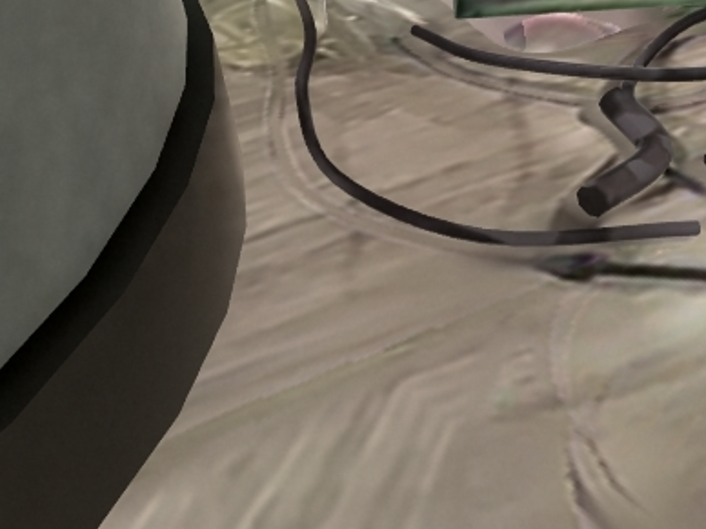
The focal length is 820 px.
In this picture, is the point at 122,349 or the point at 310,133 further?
the point at 310,133

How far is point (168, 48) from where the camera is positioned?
0.169m

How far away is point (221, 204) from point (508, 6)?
0.183 m

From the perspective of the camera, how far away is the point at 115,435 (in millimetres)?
154

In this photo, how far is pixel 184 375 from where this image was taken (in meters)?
0.174

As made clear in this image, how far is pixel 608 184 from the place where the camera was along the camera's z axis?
27.4cm

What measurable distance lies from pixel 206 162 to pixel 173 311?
1.35 inches

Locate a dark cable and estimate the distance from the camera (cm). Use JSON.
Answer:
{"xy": [650, 155], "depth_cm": 28.1}

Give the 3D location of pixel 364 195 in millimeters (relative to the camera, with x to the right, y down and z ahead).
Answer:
(3, -24, 274)

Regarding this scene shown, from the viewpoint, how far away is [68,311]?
0.141 metres

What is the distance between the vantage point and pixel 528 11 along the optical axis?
32.4 cm

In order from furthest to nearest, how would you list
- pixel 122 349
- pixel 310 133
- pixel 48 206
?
pixel 310 133, pixel 122 349, pixel 48 206

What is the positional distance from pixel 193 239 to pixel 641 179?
17.0cm

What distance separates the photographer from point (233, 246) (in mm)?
199

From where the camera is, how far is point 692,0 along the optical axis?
32.4cm

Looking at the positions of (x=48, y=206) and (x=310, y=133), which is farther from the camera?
(x=310, y=133)

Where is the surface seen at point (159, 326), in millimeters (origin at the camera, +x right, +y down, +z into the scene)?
(-38, 12, 160)

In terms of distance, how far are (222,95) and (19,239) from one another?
90 mm
